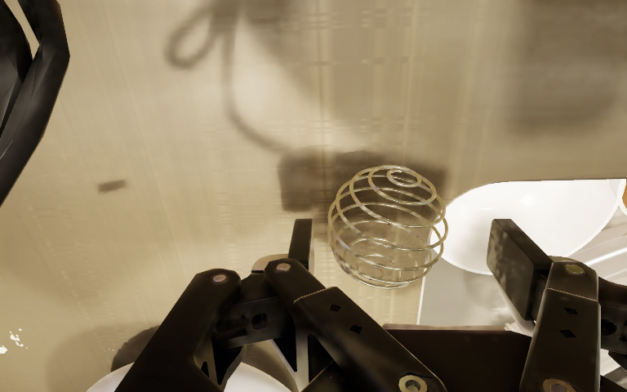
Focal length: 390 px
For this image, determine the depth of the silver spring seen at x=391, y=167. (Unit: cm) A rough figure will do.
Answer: 17 centimeters
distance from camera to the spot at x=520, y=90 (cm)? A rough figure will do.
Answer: 17 centimeters
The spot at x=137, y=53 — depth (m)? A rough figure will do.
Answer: 0.16 meters
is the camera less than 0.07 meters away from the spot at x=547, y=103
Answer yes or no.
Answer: No
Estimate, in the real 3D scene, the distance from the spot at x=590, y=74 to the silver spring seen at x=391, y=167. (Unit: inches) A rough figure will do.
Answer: 4 inches
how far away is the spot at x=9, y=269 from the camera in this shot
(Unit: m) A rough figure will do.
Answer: 0.23 meters
